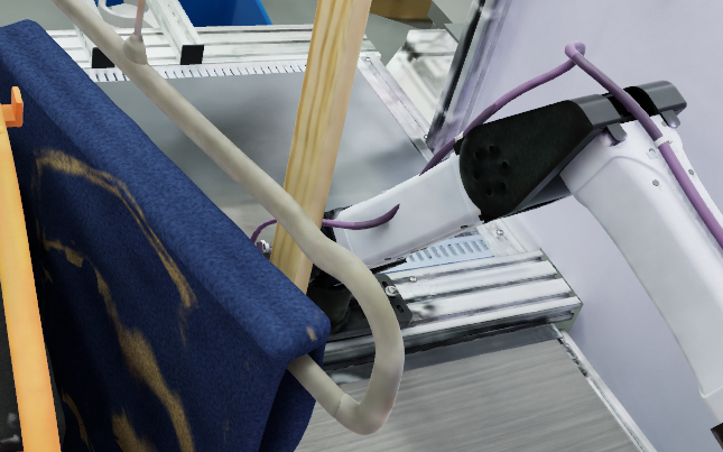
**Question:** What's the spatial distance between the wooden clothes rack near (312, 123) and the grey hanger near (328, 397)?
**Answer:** approx. 174 mm

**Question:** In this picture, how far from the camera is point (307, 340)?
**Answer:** approx. 377 mm

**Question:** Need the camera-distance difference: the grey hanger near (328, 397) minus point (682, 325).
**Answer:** approx. -204 mm

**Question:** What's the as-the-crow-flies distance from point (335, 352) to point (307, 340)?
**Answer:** approx. 586 mm

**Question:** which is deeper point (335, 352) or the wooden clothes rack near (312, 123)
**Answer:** point (335, 352)

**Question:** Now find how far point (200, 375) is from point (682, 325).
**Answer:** approx. 304 mm

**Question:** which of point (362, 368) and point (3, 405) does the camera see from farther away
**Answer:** point (362, 368)

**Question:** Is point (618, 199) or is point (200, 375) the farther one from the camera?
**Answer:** point (618, 199)

